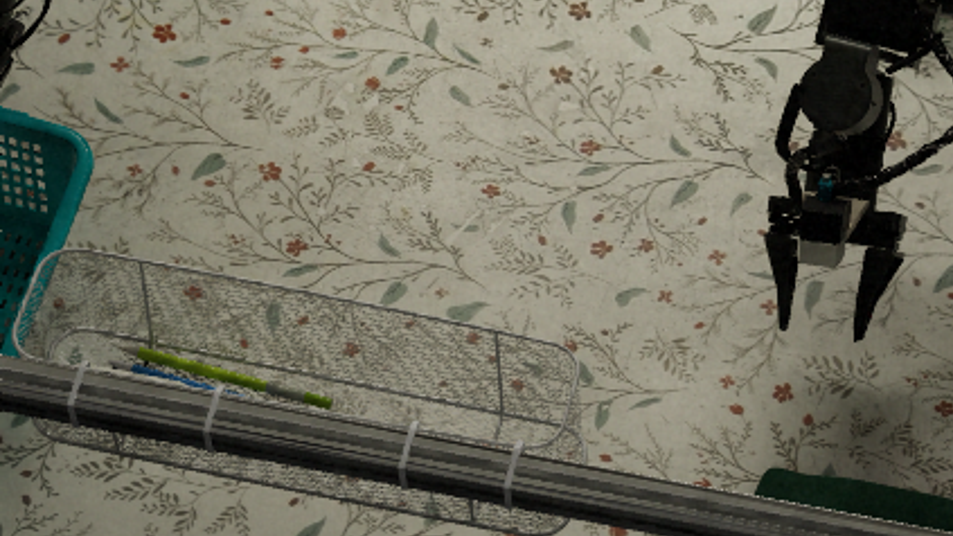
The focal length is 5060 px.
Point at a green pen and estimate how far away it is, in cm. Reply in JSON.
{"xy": [156, 354], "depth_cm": 362.8}
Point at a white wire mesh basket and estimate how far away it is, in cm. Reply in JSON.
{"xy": [483, 525], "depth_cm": 356.2}
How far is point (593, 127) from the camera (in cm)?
413.6
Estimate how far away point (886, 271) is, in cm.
389.6
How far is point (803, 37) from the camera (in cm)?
417.3
